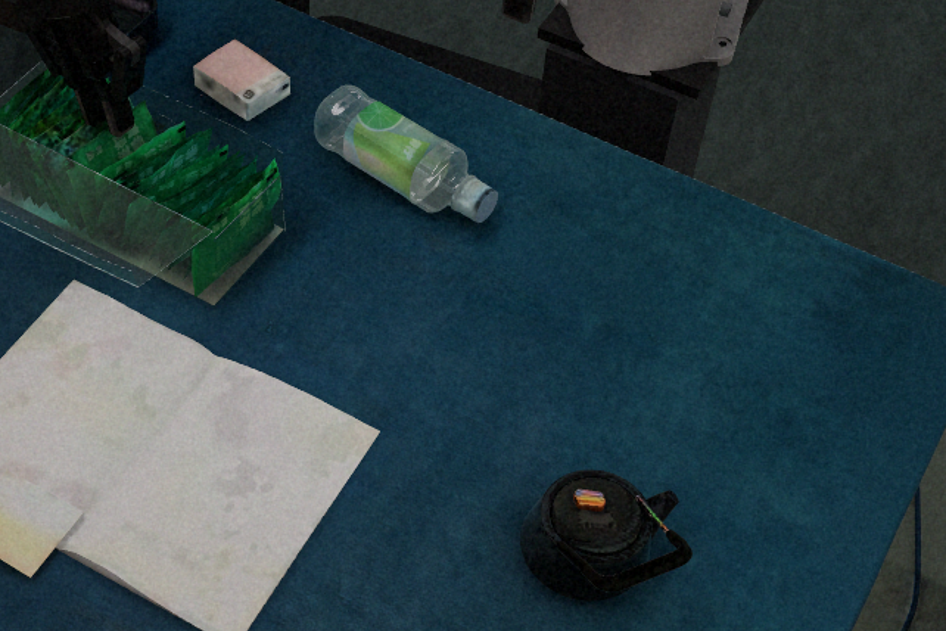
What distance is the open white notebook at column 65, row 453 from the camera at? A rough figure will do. around 47 in
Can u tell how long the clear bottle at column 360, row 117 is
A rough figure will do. around 6 in
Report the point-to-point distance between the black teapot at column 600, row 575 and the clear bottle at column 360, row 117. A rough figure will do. around 20 in
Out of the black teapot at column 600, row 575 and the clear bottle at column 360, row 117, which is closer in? the black teapot
